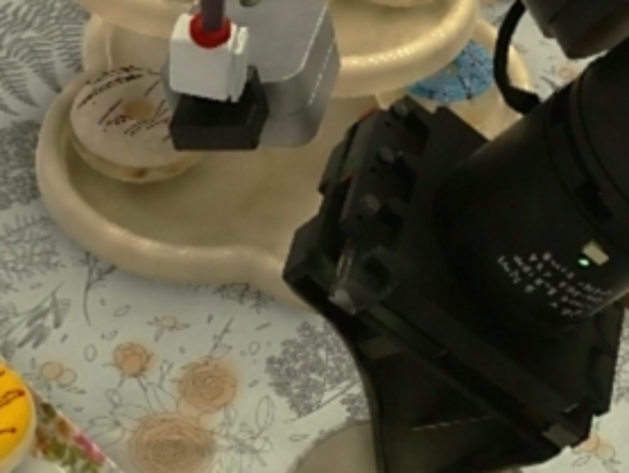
Which is the closer of the two, point (207, 218) or point (555, 254)?
=> point (555, 254)
Next, the distance between point (378, 252) and point (148, 100). I need it in millimeters.
=> 509
Range to point (166, 308), in millimeters?
=> 949
Say the depth of point (148, 100). I need it in millimeters.
=> 1009
Please tell me the depth of point (530, 331) as seen from the camera. I need it in millimeters.
=> 535
How far off is point (378, 252) from whoever took this picture, in millimeters?
=> 517
Estimate the camera's range to point (544, 222). I need it in millimeters.
=> 508
